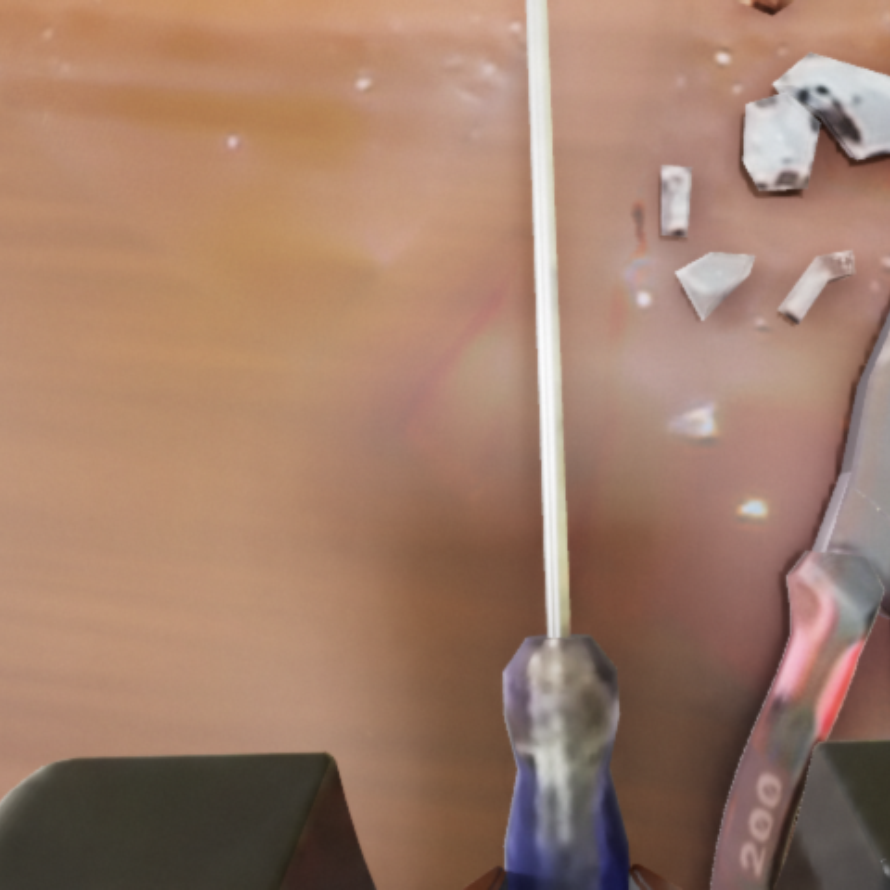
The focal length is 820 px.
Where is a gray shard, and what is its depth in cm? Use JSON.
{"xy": [709, 290], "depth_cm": 20.8}
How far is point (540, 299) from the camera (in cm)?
15.9
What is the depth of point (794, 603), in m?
0.192
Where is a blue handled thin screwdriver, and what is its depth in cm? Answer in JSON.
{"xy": [559, 701], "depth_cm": 13.9}
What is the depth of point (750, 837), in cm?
18.1
